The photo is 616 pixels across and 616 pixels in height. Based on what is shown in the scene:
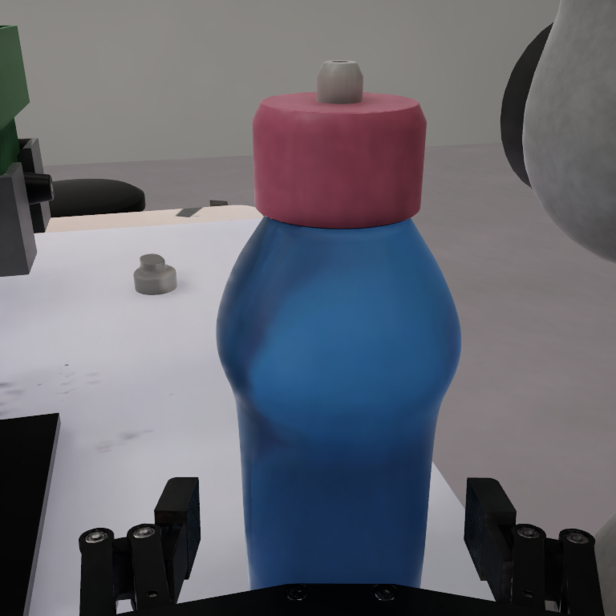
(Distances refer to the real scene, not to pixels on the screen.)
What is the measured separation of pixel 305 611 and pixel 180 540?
0.149 feet

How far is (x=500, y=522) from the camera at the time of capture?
158mm

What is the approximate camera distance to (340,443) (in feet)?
0.42

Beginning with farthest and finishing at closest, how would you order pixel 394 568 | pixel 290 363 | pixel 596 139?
1. pixel 596 139
2. pixel 394 568
3. pixel 290 363

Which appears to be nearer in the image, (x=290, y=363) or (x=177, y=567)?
(x=290, y=363)

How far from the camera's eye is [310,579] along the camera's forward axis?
14.4cm

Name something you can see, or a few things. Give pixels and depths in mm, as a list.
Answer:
- pink cap (338,180): 133 mm
- blue plastic bottle (366,387): 122 mm

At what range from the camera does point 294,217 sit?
5.46 inches

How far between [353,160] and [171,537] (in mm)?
93

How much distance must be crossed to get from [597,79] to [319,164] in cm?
19.4

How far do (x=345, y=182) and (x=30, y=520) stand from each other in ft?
0.74

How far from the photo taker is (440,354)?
130mm

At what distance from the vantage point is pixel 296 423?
12.6 centimetres

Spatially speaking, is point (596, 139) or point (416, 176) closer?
point (416, 176)

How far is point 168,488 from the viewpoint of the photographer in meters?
0.17

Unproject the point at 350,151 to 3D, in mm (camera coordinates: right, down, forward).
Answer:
(8, -30, 131)

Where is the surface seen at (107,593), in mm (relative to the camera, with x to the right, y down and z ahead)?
(-38, 55, 128)

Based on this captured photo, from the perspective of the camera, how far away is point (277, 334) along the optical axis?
127 millimetres
